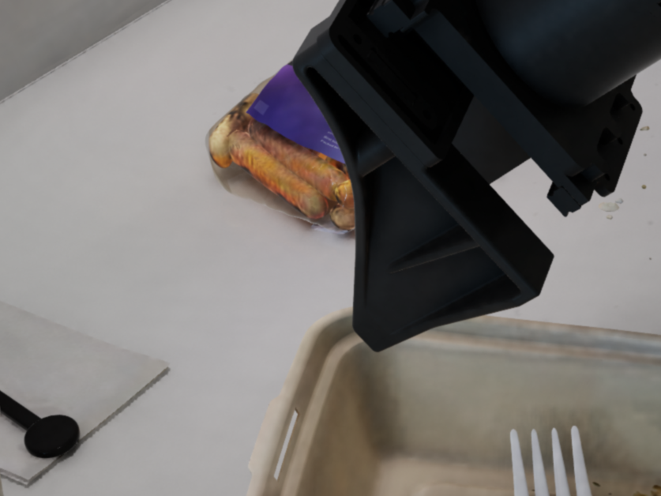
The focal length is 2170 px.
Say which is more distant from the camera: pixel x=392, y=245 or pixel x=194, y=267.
Of pixel x=392, y=245 and pixel x=194, y=267, the more remote from the camera is pixel x=194, y=267.
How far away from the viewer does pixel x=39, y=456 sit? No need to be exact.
The distance from the camera to pixel x=39, y=456 is 80 cm.
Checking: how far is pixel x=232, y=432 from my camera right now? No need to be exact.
Pixel x=232, y=432 is at a depth of 80 cm.
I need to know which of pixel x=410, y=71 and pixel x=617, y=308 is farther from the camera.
Of pixel x=410, y=71 and pixel x=617, y=308, the one with the larger depth is pixel x=617, y=308.
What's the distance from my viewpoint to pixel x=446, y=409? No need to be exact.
The z-distance from the camera to pixel x=446, y=409 is 74 cm.
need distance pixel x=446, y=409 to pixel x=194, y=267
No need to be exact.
Taking depth into account, pixel x=446, y=409 and pixel x=194, y=267 are 19 cm apart.
